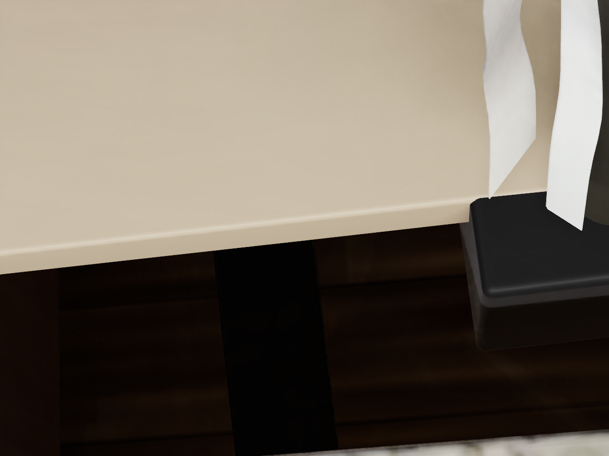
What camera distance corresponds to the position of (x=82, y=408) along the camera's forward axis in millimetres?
1289

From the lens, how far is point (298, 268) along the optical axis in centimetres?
117.8

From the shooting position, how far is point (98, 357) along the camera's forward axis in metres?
1.30

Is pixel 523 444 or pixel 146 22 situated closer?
pixel 523 444

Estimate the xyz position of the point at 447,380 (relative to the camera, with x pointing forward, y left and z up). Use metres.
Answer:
(1.265, -0.131, -0.139)

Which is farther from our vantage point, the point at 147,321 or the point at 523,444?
the point at 147,321

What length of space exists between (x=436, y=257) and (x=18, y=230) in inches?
35.84

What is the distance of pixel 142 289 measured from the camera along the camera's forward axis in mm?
1318

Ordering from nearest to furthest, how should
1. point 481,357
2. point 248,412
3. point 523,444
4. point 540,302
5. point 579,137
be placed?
point 579,137 < point 523,444 < point 540,302 < point 248,412 < point 481,357

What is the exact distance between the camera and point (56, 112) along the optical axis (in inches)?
16.72

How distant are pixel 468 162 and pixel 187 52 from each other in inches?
3.66

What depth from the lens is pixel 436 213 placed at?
1.346 feet

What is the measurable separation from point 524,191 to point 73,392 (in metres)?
0.95

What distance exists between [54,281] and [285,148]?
81.6 centimetres

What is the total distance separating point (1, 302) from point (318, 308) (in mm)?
273

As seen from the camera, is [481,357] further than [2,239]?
Yes

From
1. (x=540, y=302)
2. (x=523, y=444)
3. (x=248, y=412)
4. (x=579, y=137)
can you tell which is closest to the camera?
(x=579, y=137)

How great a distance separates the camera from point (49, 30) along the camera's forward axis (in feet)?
1.42

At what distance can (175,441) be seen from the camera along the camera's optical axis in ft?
4.17

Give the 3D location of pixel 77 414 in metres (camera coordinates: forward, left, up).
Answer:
(1.288, 0.210, -0.173)

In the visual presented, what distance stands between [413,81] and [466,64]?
0.054ft

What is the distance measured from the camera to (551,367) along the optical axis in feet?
4.13

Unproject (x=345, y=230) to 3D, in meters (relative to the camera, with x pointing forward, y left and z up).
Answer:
(0.418, -0.012, -0.001)
